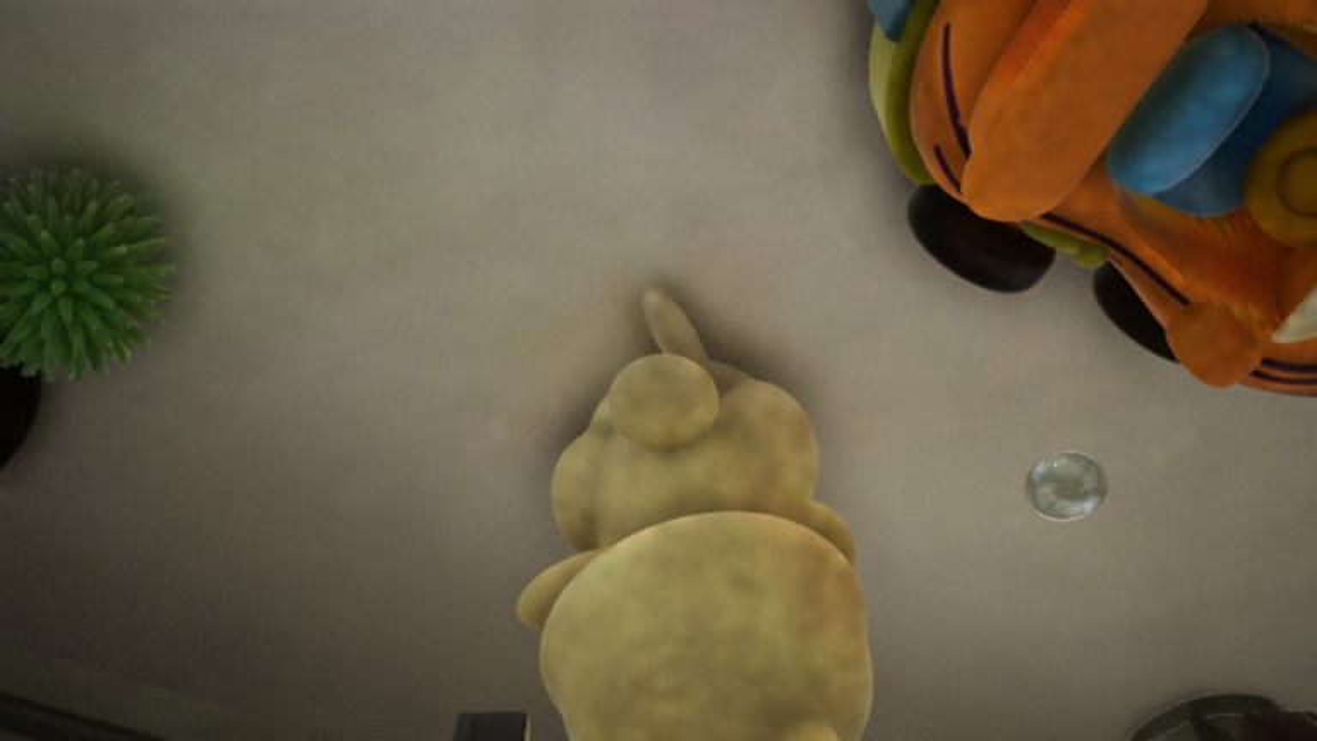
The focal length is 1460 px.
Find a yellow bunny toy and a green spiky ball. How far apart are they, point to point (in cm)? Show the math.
Yellow bunny toy: pixel (674, 623), depth ~ 24.3 cm
Green spiky ball: pixel (90, 242), depth ~ 26.3 cm
Gap in the image plane ~ 12.4 cm
Depth gap = 26.3 - 24.3 = 2.0 cm
Total distance = sqrt(gap in the image plane**2 + depth gap**2) = sqrt(12.4**2 + 2.0**2) = 12.6 cm
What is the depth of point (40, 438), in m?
0.319
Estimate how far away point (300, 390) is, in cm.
31.4
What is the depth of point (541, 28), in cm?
26.9
